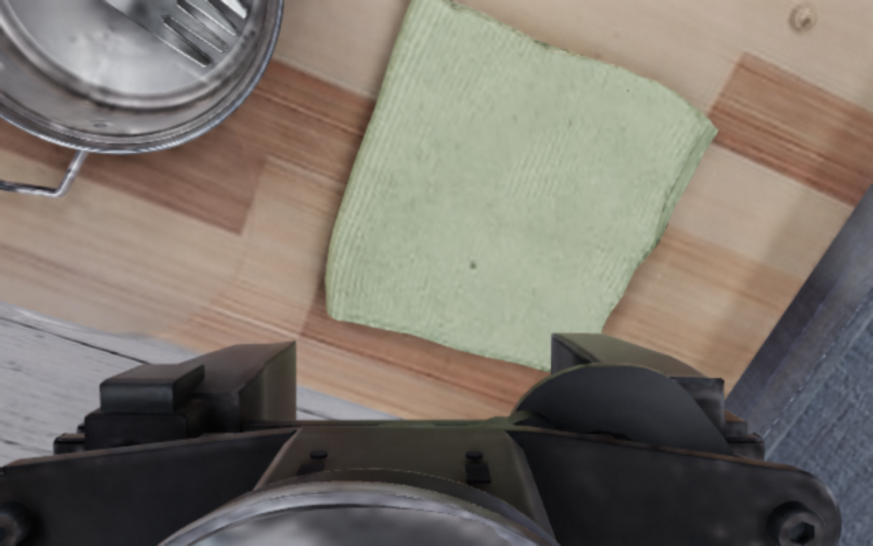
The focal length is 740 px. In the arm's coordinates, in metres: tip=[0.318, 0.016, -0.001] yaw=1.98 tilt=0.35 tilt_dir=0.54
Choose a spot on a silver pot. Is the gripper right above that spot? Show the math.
Silver pot: pixel (115, 77)
Spot straight below the gripper: (413, 224)
Error right in the image ≈ -0.090 m
Error up in the image ≈ 0.046 m
Image right, in the arm's axes = (cos(yaw), sin(yaw)) = (cos(1.98), sin(1.98)) = (-0.398, 0.917)
Image up, in the arm's axes = (-sin(yaw), cos(yaw)) = (-0.917, -0.398)
Move = error right × image right + error up × image up = -0.090 × (-0.398, 0.917) + 0.046 × (-0.917, -0.398) = (-0.006, -0.101) m
New position = tip + move = (0.318, 0.016) + (-0.006, -0.101) = (0.312, -0.085) m
Length of the move = √((-0.006)² + (-0.101)²) = 0.101 m
Lined up (within 0.02 m)? 0.101 ≥ 0.02, so no
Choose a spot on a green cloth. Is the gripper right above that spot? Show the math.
Green cloth: pixel (505, 231)
Spot straight below the gripper: (413, 224)
Error right in the image ≈ 0.031 m
Error up in the image ≈ -0.005 m
Image right, in the arm's axes = (cos(yaw), sin(yaw)) = (cos(1.98), sin(1.98)) = (-0.398, 0.917)
Image up, in the arm's axes = (-sin(yaw), cos(yaw)) = (-0.917, -0.398)
Move = error right × image right + error up × image up = 0.031 × (-0.398, 0.917) + (-0.005) × (-0.917, -0.398) = (-0.008, 0.030) m
New position = tip + move = (0.318, 0.016) + (-0.008, 0.030) = (0.310, 0.046) m
Length of the move = √((-0.008)² + 0.030²) = 0.031 m
Lined up (within 0.02 m)? 0.031 ≥ 0.02, so no
